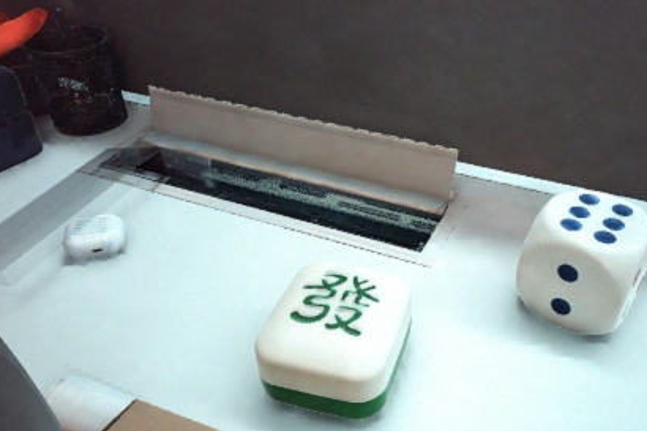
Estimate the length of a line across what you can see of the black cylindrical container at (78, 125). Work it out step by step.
Actual size ≈ 8.5 cm
Opposite edges: (39, 88), (112, 56)
Size in the image = √((112 − 39)² + (88 − 56)²) = 80 px
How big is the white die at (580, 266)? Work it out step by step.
Actual size ≈ 10.9 cm
Opposite edges: (552, 323), (616, 195)
Size in the image = √((616 − 552)² + (323 − 195)²) = 143 px
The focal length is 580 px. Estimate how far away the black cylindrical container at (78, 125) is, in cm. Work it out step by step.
Distance = focal length × actual size / size in the image = 580 × 8.5 / 80 = 61.6 cm
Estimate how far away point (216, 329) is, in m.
0.444
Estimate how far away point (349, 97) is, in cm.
60.7
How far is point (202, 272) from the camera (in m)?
0.495
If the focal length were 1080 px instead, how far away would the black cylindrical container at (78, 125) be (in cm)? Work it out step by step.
Distance = focal length × actual size / size in the image = 1080 × 8.5 / 80 = 114.8 cm
